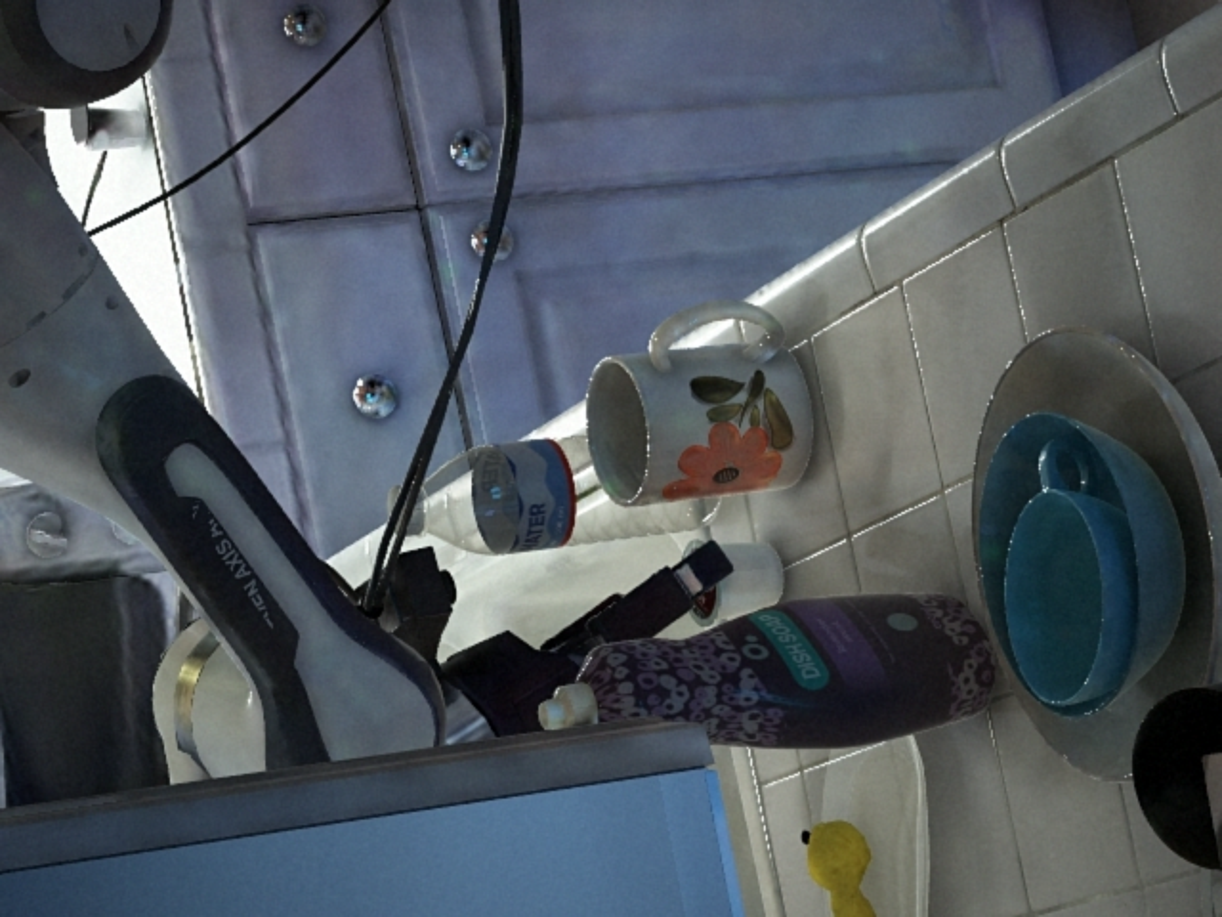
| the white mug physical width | 0.4 ft. |
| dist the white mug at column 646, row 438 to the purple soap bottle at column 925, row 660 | 0.9 ft. |
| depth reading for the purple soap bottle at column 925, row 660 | 6.8 ft. |
